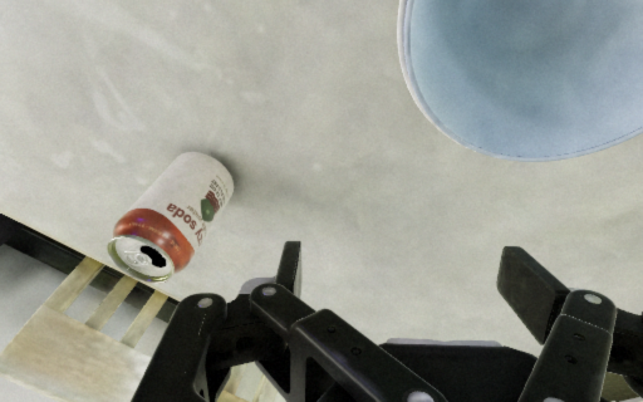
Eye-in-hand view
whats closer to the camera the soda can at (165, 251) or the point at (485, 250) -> soda can at (165, 251)
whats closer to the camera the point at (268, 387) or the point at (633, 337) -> point at (633, 337)
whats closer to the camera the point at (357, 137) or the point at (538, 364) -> point at (538, 364)
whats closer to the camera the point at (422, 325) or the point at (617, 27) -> point at (617, 27)
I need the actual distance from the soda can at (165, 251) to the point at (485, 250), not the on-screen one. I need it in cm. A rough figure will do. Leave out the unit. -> 31
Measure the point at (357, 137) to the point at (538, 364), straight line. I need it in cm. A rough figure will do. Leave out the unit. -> 25
